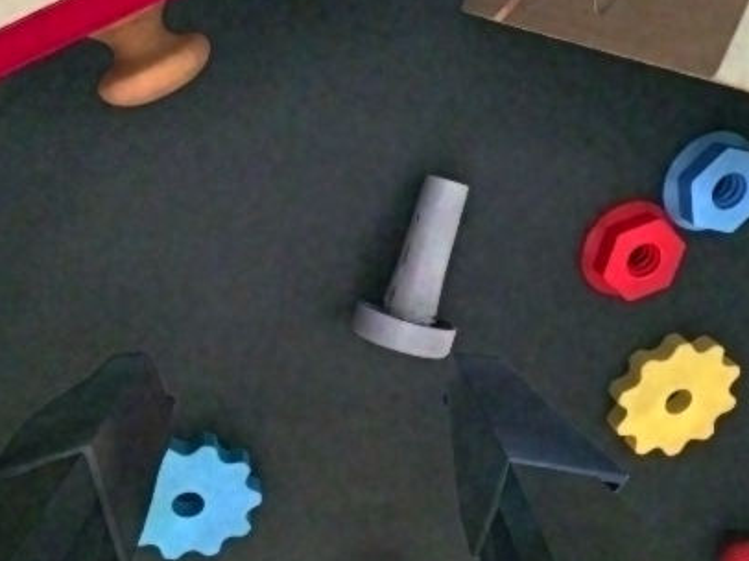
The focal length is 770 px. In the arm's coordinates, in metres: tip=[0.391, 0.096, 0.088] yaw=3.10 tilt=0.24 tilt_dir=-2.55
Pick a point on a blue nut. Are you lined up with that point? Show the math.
Blue nut: pixel (738, 170)
Going straight down, the gripper lands at: (249, 171)
Gap right in the picture ≈ 0.163 m
Gap up in the picture ≈ -0.005 m
Picture right, in the arm's axes = (cos(yaw), sin(yaw)) = (cos(3.10), sin(3.10)) = (-0.999, 0.042)
Picture up, in the arm's axes = (-sin(yaw), cos(yaw)) = (-0.042, -0.999)
Move = gap right × picture right + gap up × picture up = 0.163 × (-0.999, 0.042) + (-0.005) × (-0.042, -0.999) = (-0.163, 0.012) m
Goal = tip + move = (0.391, 0.096) + (-0.163, 0.012) = (0.228, 0.108) m
Length of the move = √((-0.163)² + 0.012²) = 0.163 m
Lined up (within 0.02 m)? 0.163 ≥ 0.02, so no
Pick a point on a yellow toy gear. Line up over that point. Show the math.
Yellow toy gear: pixel (685, 362)
Going straight down, the gripper lands at: (249, 171)
Gap right in the picture ≈ 0.163 m
Gap up in the picture ≈ -0.081 m
Picture right, in the arm's axes = (cos(yaw), sin(yaw)) = (cos(3.10), sin(3.10)) = (-0.999, 0.042)
Picture up, in the arm's axes = (-sin(yaw), cos(yaw)) = (-0.042, -0.999)
Move = gap right × picture right + gap up × picture up = 0.163 × (-0.999, 0.042) + (-0.081) × (-0.042, -0.999) = (-0.159, 0.088) m
Goal = tip + move = (0.391, 0.096) + (-0.159, 0.088) = (0.232, 0.184) m
Length of the move = √((-0.159)² + 0.088²) = 0.182 m
Lined up before moving (within 0.02 m)? 0.182 ≥ 0.02, so no
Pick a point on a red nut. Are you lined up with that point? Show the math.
Red nut: pixel (652, 266)
Going straight down, the gripper lands at: (249, 171)
Gap right in the picture ≈ 0.139 m
Gap up in the picture ≈ -0.039 m
Picture right, in the arm's axes = (cos(yaw), sin(yaw)) = (cos(3.10), sin(3.10)) = (-0.999, 0.042)
Picture up, in the arm's axes = (-sin(yaw), cos(yaw)) = (-0.042, -0.999)
Move = gap right × picture right + gap up × picture up = 0.139 × (-0.999, 0.042) + (-0.039) × (-0.042, -0.999) = (-0.137, 0.045) m
Goal = tip + move = (0.391, 0.096) + (-0.137, 0.045) = (0.254, 0.141) m
Length of the move = √((-0.137)² + 0.045²) = 0.144 m
Lined up (within 0.02 m)? 0.144 ≥ 0.02, so no
